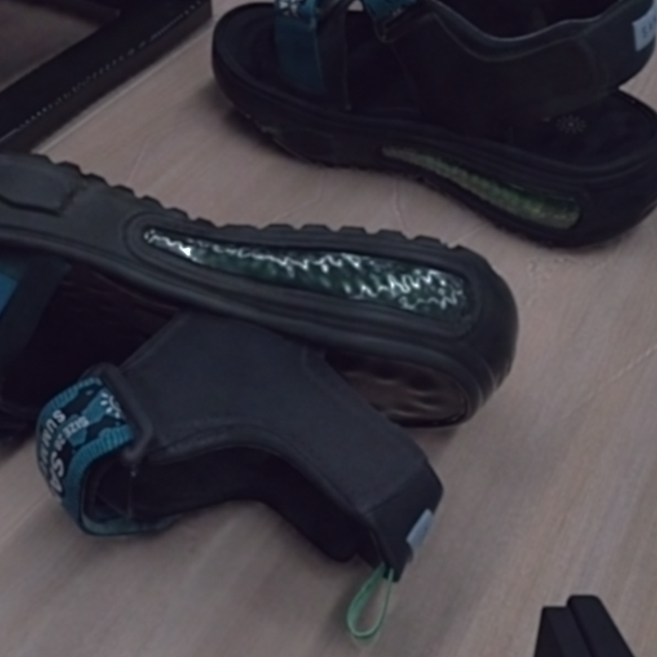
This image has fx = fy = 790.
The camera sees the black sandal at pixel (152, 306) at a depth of 8.0 inches.
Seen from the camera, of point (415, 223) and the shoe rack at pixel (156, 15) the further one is the shoe rack at pixel (156, 15).
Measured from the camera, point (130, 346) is 9.3 inches away.
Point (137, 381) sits 6.8 inches from the camera.
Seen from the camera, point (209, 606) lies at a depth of 7.7 inches.
